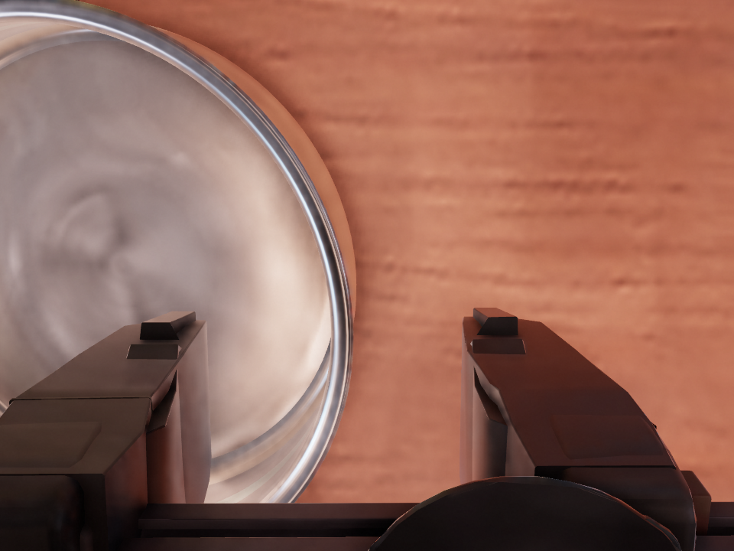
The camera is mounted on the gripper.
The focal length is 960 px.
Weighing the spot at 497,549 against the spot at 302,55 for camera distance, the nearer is the spot at 497,549.
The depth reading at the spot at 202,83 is 14 centimetres.
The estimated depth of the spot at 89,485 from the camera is 9 centimetres.
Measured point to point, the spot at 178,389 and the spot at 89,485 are 3 centimetres apart.
